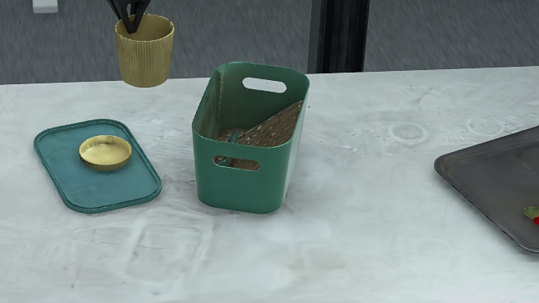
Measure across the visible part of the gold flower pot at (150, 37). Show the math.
Real size ≈ 8.8 cm
Edge pixels: (117, 50), (171, 50)
Size in pixels = 171 − 117 = 54 px
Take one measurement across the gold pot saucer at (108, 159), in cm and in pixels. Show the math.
Real size ≈ 9.2 cm
Edge pixels: (78, 153), (131, 153)
Size in pixels = 131 − 78 = 53 px
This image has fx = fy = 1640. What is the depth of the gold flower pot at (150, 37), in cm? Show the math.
Distance = focal length × real size / size in pixels = 1640 × 8.8 / 54 = 267.3 cm
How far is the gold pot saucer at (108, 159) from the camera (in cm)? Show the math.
Distance = focal length × real size / size in pixels = 1640 × 9.2 / 53 = 284.7 cm
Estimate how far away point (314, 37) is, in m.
3.427
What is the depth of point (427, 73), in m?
3.102
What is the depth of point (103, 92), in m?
3.012
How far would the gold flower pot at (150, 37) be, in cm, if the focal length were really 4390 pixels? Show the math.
Distance = focal length × real size / size in pixels = 4390 × 8.8 / 54 = 715.4 cm
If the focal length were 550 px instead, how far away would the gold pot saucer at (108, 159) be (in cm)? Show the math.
Distance = focal length × real size / size in pixels = 550 × 9.2 / 53 = 95.5 cm
